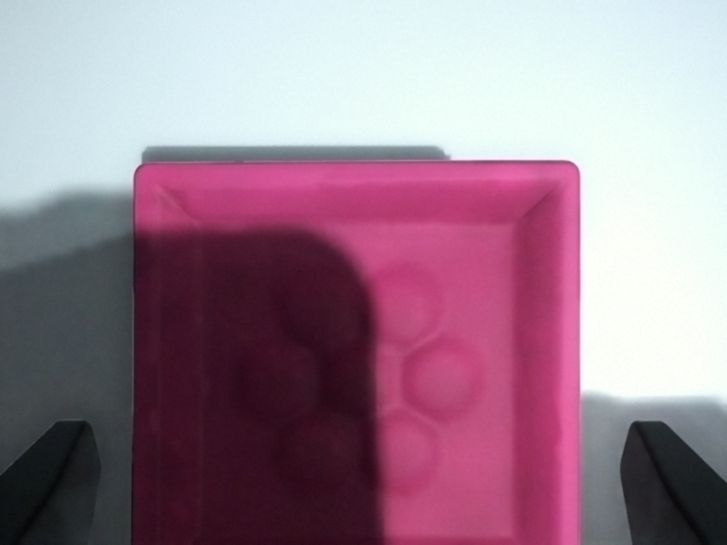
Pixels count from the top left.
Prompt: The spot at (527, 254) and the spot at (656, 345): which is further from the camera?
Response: the spot at (656, 345)

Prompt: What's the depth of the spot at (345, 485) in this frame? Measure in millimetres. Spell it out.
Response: one hundred five millimetres

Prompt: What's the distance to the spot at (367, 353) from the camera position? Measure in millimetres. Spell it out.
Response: one hundred four millimetres

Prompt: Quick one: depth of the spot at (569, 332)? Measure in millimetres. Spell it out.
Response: one hundred two millimetres

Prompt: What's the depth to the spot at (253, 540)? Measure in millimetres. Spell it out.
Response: one hundred four millimetres

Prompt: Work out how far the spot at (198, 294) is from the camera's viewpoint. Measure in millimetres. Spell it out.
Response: one hundred five millimetres

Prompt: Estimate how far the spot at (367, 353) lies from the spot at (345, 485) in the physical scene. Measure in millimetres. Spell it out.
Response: seventeen millimetres

